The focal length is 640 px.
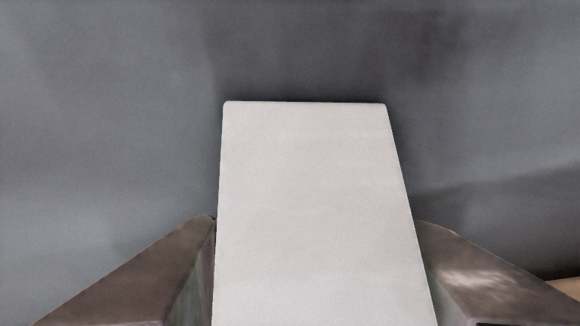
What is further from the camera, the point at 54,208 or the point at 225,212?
the point at 54,208

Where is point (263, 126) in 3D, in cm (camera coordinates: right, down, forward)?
(-0.3, -0.4, 7.7)

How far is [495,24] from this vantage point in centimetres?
7.7

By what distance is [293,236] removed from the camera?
0.214 feet

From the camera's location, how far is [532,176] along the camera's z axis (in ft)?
0.31

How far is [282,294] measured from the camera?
0.06 m

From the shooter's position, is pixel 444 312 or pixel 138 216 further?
pixel 138 216

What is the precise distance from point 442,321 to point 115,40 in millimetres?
49

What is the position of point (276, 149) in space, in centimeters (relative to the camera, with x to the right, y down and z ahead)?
(-0.2, -0.2, 7.4)

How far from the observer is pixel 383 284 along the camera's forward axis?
0.06m

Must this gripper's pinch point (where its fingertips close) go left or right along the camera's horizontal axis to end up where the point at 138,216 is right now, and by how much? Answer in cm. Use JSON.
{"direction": "left", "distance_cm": 2.5}

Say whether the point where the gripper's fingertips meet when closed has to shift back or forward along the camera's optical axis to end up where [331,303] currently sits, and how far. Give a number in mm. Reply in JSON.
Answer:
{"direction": "back", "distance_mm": 29}

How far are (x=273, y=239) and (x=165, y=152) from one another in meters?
0.03

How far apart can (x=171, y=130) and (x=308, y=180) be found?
0.03m

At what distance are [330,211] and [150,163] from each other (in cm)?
3.4

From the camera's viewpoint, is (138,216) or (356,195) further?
(138,216)

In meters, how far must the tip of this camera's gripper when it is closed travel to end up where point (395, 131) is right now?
0.02

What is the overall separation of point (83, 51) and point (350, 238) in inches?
1.57

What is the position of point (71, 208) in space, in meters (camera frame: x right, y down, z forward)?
(-0.034, 0.007, 0.098)

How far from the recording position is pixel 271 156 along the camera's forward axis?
0.07m

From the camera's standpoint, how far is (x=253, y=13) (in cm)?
7.5

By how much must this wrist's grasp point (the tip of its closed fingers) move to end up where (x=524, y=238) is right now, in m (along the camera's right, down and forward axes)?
(0.038, 0.003, 0.017)

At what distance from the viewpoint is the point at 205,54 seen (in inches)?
3.11

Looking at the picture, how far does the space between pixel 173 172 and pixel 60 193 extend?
0.02 meters

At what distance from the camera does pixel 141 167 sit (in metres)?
0.09
